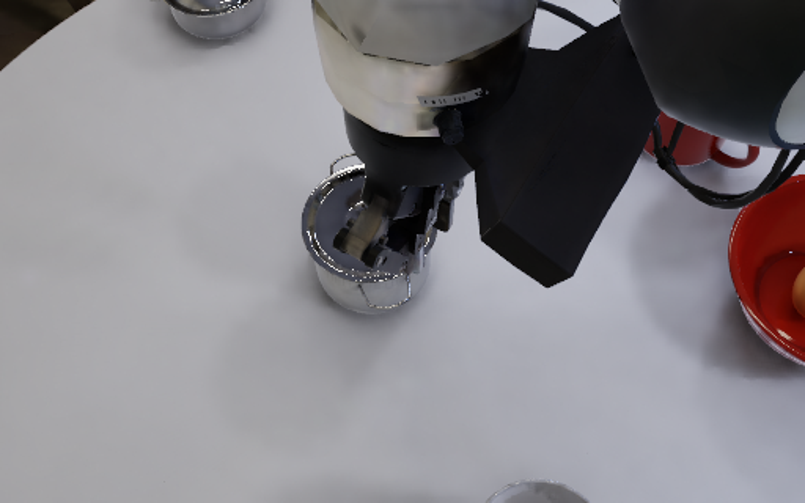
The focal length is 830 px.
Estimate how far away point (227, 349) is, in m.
0.629
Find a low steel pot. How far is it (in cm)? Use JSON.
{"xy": [225, 30], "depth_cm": 76.1}
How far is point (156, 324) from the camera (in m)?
0.640
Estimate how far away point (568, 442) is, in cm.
59.1
